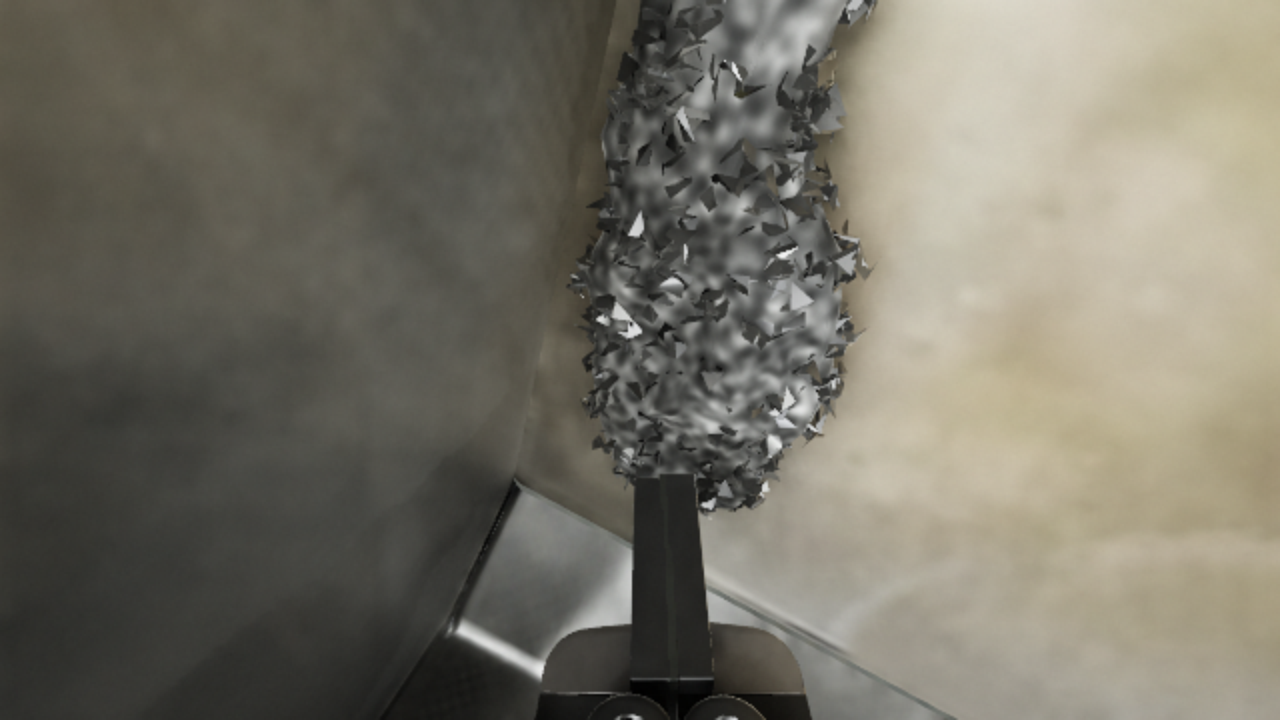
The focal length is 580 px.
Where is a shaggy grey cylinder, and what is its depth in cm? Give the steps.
Position in the image: (695, 375)
Endpoints: (582, 256), (865, 261)
Apparent span = √((865 − 582)² + (261 − 256)²) = 283 px
Physical span ≈ 5.5 cm
Distance = focal length × physical span / apparent span = 580 × 5.5 / 283 = 11.3 cm
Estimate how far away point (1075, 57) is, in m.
0.09
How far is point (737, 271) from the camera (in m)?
0.10
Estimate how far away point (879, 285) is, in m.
0.11
